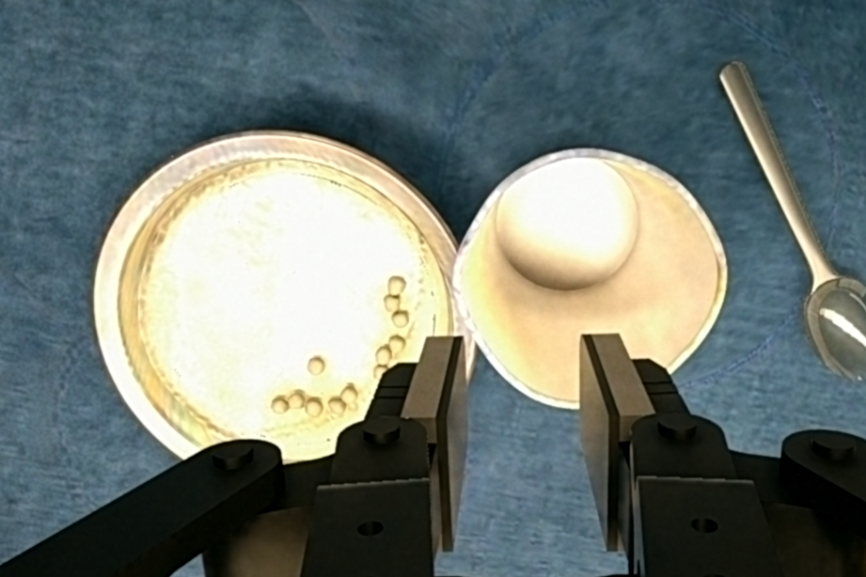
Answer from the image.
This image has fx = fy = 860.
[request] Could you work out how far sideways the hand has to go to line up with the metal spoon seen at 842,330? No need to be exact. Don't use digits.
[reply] thirteen centimetres right
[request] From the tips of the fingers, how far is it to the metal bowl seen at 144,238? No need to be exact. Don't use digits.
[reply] twenty centimetres
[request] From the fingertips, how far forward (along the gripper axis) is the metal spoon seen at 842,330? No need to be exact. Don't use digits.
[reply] eighteen centimetres
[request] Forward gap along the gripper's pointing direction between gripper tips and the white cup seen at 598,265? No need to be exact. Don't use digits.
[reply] eighteen centimetres
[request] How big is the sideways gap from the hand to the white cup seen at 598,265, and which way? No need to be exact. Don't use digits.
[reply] three centimetres right
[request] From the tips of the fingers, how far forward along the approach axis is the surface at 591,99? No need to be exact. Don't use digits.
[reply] eighteen centimetres
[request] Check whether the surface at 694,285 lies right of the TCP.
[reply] yes
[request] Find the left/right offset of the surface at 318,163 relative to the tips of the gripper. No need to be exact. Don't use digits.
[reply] seven centimetres left
